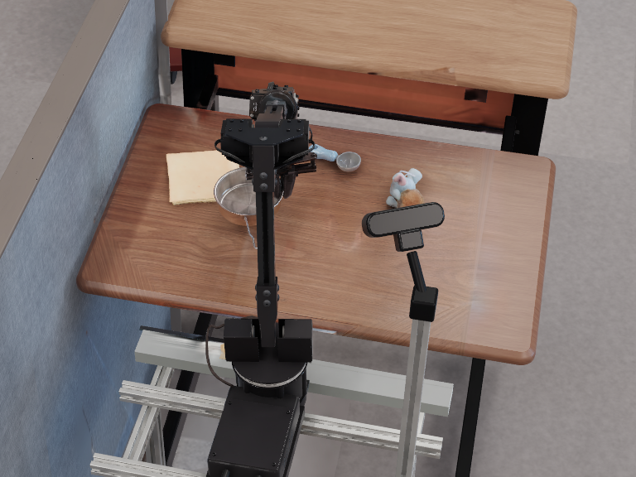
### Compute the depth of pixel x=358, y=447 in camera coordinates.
8.9 feet

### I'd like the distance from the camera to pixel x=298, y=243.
7.1 feet

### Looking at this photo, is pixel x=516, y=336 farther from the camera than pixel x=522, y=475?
No

